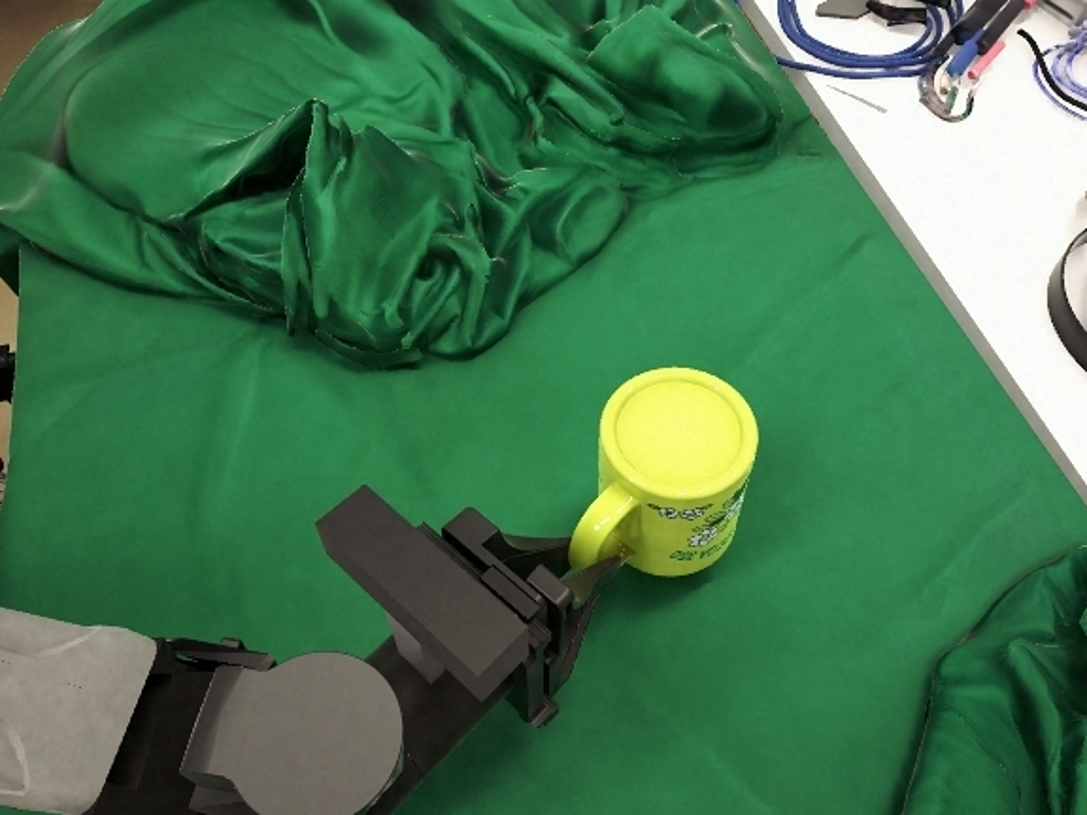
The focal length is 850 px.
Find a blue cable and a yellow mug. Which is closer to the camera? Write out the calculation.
Blue cable: pixel (874, 63), depth ≈ 85.1 cm
Yellow mug: pixel (655, 527), depth ≈ 45.8 cm
Comparison: 45.8 < 85.1
Closer: yellow mug
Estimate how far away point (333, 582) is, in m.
0.55
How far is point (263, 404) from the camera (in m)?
0.62
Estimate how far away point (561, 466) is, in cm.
59.0
